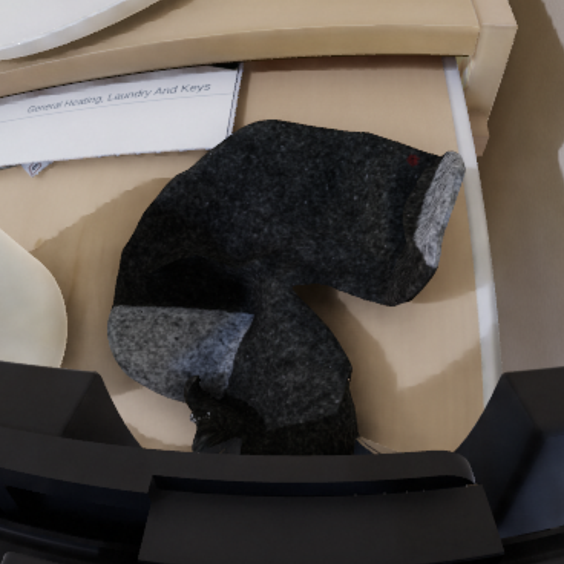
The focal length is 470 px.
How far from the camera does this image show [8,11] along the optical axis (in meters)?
0.237

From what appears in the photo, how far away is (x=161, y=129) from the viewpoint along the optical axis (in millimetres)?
225

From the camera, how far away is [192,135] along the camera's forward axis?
0.221m

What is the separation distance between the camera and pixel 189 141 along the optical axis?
220mm

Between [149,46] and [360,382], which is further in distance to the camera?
[149,46]

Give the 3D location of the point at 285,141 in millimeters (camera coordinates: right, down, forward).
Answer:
(1, -55, 181)

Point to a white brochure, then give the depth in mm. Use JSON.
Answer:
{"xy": [71, 124], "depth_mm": 238}

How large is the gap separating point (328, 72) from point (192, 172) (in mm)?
101

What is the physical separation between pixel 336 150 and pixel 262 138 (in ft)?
0.098

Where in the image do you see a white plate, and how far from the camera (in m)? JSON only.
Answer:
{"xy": [51, 6], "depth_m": 0.228}

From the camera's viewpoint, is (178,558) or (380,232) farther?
(380,232)

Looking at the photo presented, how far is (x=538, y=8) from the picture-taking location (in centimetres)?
33.4

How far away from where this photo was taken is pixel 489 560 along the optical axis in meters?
0.031

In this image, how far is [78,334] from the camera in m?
0.201

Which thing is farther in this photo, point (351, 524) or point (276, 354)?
point (276, 354)

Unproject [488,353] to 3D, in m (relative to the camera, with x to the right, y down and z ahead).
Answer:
(0.080, 0.029, 0.172)

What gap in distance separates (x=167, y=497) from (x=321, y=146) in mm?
163

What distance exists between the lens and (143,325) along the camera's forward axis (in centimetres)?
17.9

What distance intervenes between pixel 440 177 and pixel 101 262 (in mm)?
153

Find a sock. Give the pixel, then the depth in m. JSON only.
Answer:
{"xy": [328, 189], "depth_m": 0.185}
